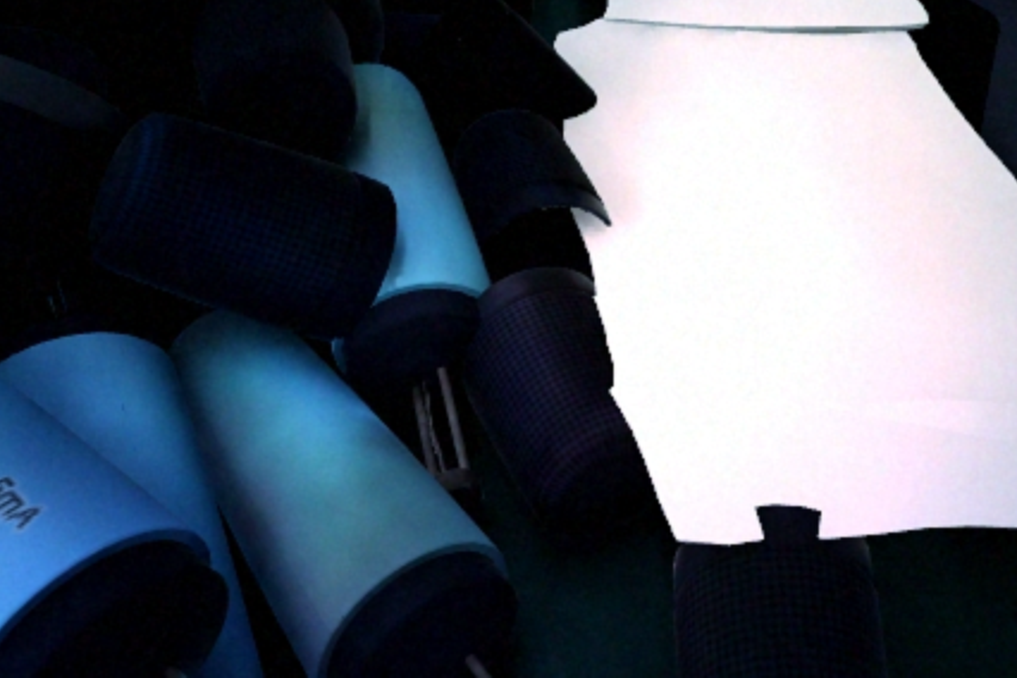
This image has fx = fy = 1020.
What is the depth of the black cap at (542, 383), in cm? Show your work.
True span ≈ 5.6 cm
Edge pixels: (510, 274), (587, 534)
Span in the image = √((587 - 510)² + (534 - 274)²) = 271 px
Distance = focal length × true span / span in the image = 1020 × 5.6 / 271 = 21.1 cm
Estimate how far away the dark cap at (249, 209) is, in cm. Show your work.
True span ≈ 3.3 cm
Edge pixels: (217, 307), (272, 143)
Span in the image = √((272 - 217)² + (307 - 143)²) = 173 px
Distance = focal length × true span / span in the image = 1020 × 3.3 / 173 = 19.5 cm
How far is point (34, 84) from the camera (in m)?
0.185
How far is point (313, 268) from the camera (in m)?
0.197
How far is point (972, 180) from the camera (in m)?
0.287
